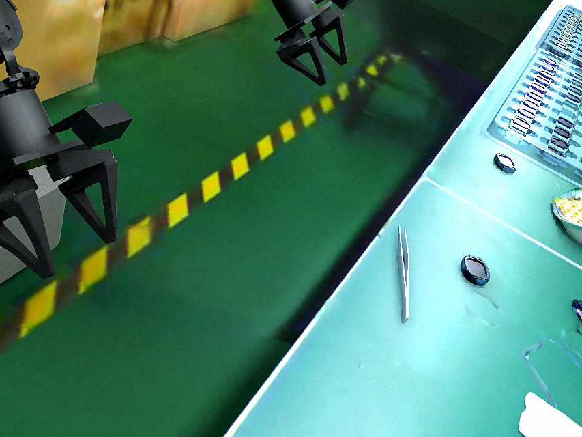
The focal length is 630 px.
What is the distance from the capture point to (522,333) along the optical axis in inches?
19.75

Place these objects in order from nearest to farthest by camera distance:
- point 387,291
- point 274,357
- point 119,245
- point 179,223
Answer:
1. point 387,291
2. point 274,357
3. point 119,245
4. point 179,223

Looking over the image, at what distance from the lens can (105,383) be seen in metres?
1.27

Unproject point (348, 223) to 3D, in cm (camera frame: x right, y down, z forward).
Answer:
(18.2, 1.6, 197.7)

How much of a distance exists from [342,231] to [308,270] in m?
0.25

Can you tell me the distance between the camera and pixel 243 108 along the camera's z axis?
2313mm

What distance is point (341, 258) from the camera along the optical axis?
1832 millimetres

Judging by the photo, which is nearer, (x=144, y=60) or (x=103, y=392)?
(x=103, y=392)

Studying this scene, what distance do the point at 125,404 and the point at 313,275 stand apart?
657 mm

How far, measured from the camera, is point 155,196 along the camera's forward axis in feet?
5.81

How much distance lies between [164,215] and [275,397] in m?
1.39

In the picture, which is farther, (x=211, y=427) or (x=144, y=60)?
(x=144, y=60)

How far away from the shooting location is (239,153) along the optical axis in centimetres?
207.5

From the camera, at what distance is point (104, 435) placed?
1189mm

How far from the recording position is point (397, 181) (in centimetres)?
227.4

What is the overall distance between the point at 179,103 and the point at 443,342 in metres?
1.87

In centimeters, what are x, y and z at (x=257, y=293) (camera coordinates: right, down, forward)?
(-8.5, 19.1, 161.0)
